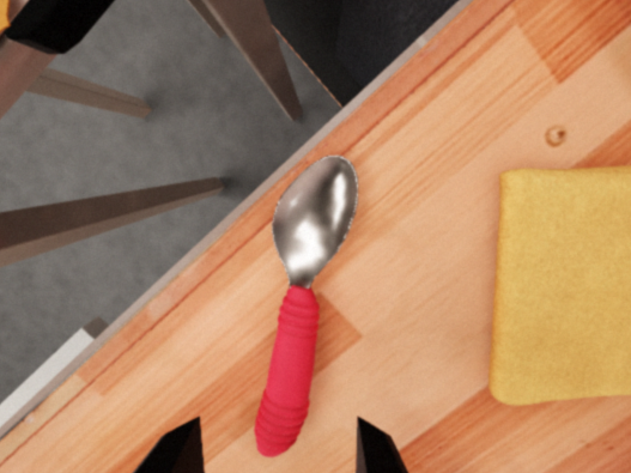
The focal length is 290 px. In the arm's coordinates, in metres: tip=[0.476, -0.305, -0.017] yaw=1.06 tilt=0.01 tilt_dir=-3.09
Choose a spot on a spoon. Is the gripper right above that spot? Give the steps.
Spoon: pixel (319, 205)
Spot straight below the gripper: (291, 364)
Error right in the image ≈ 0.012 m
Error up in the image ≈ 0.068 m
Image right, in the arm's axes = (cos(yaw), sin(yaw)) = (cos(1.06), sin(1.06)) = (0.489, 0.872)
Image up, in the arm's axes = (-sin(yaw), cos(yaw)) = (-0.872, 0.489)
Move = error right · image right + error up · image up = 0.012 · (0.489, 0.872) + 0.068 · (-0.872, 0.489) = (-0.053, 0.044) m
Goal = tip + move = (0.476, -0.305) + (-0.053, 0.044) = (0.423, -0.261) m
Distance to move = √((-0.053)² + 0.044²) = 0.069 m
Lined up (within 0.02 m)? 0.069 ≥ 0.02, so no
